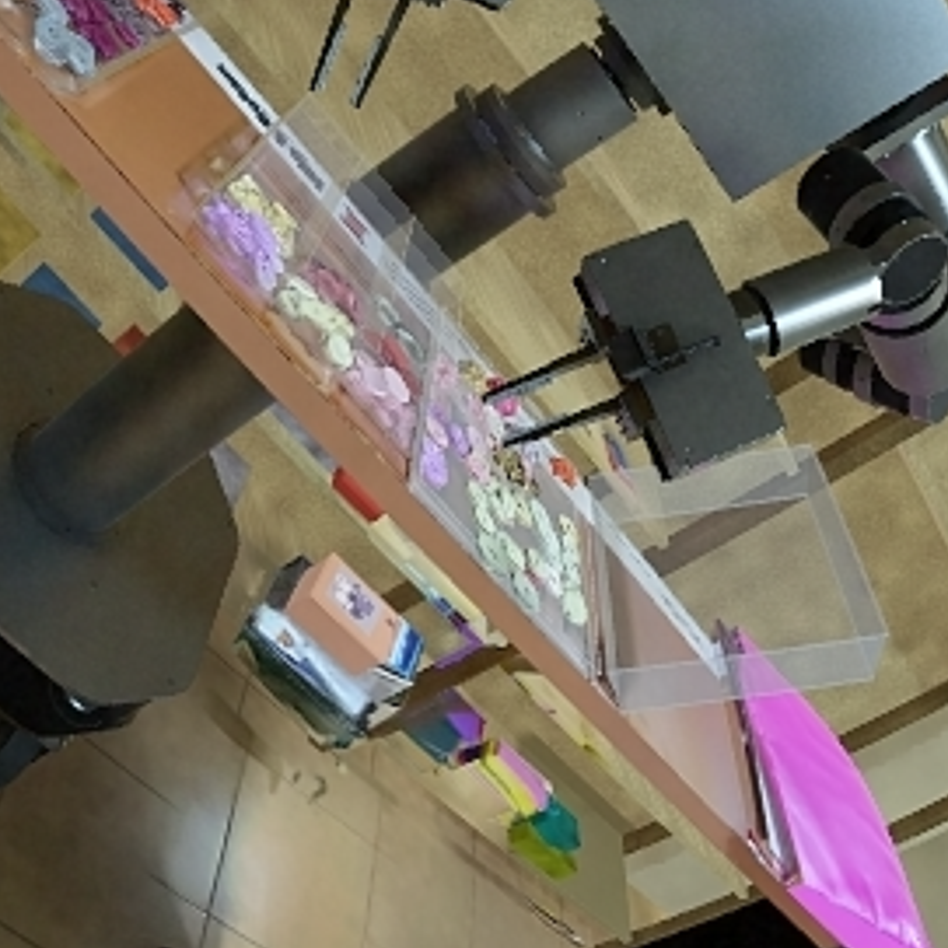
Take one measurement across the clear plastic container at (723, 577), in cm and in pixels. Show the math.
Physical span ≈ 19.7 cm
Edge pixels: (601, 595), (860, 559)
Span in pixels = √((860 − 601)² + (595 − 559)²) = 261 px
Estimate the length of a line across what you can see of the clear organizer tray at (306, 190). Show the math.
Physical span ≈ 19.2 cm
Edge pixels: (248, 151), (454, 383)
Span in pixels = √((454 − 248)² + (383 − 151)²) = 310 px
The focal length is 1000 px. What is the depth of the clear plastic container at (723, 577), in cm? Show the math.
Distance from the camera = focal length × physical span / span in pixels = 1000 × 19.7 / 261 = 75.5 cm
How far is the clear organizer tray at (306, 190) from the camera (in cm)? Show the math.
Distance from the camera = focal length × physical span / span in pixels = 1000 × 19.2 / 310 = 61.9 cm
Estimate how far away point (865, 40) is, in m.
0.867
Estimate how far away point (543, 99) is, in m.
0.952
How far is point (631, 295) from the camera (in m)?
0.600
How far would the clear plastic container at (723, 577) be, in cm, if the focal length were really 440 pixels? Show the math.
Distance from the camera = focal length × physical span / span in pixels = 440 × 19.7 / 261 = 33.2 cm
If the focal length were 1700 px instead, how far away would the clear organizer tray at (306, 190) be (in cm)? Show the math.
Distance from the camera = focal length × physical span / span in pixels = 1700 × 19.2 / 310 = 105.3 cm
